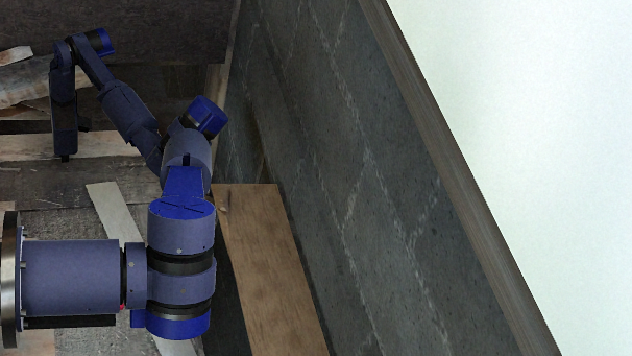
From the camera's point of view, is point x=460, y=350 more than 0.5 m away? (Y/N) Y
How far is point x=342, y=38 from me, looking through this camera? 1.45 m
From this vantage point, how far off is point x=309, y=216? 1.66 m
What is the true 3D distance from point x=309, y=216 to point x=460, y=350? 0.58 m
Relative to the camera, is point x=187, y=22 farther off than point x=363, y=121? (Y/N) Y
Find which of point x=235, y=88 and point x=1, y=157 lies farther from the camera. point x=235, y=88
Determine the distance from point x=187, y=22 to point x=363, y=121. 0.76 m
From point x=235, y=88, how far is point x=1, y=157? 0.58 m
